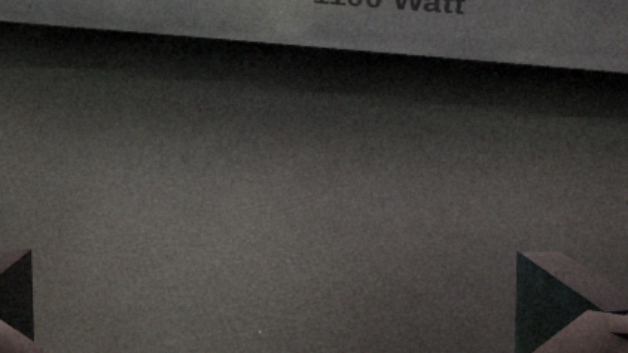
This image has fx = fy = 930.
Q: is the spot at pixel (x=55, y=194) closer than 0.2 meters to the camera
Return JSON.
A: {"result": false}
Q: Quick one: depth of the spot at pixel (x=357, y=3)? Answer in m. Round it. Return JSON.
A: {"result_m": 0.34}
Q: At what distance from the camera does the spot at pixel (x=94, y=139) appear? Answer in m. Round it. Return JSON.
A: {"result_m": 0.36}
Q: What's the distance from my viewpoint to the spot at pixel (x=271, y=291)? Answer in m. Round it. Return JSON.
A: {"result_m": 0.31}
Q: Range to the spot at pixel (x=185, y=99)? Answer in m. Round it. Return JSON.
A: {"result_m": 0.37}
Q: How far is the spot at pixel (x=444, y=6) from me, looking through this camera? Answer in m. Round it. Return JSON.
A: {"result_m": 0.33}
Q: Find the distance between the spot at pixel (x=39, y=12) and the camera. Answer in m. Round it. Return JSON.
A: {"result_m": 0.36}
